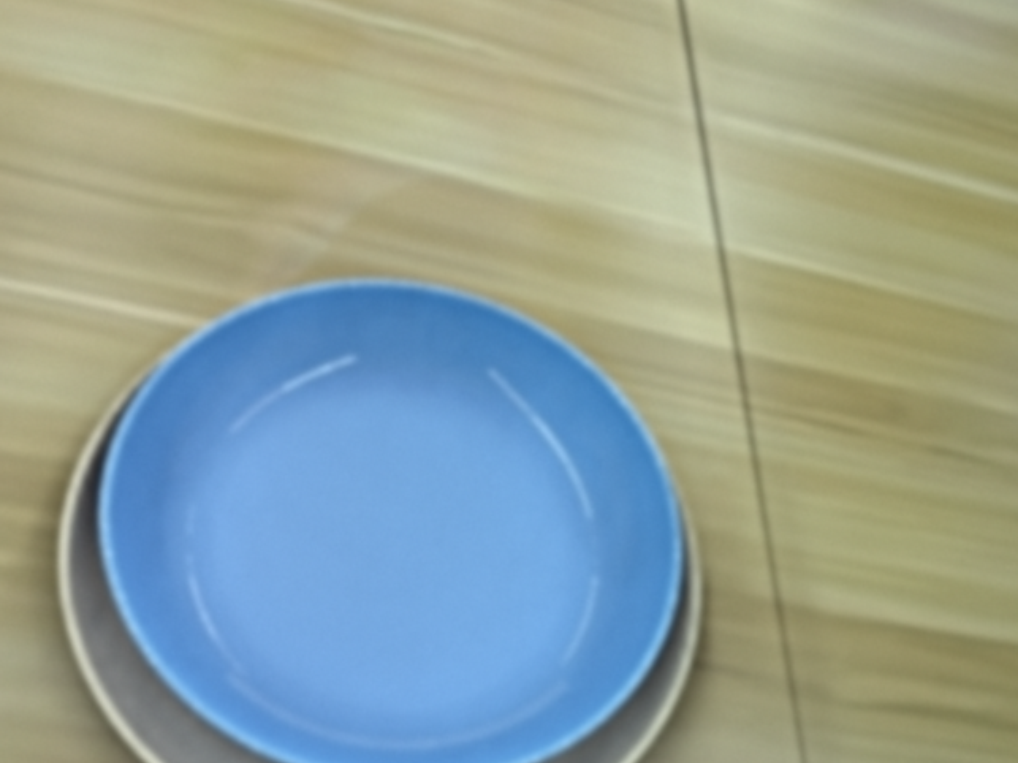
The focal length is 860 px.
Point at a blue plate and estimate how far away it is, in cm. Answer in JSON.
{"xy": [304, 448], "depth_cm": 32.7}
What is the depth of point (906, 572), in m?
0.380
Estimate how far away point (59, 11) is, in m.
0.457
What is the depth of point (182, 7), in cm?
48.8
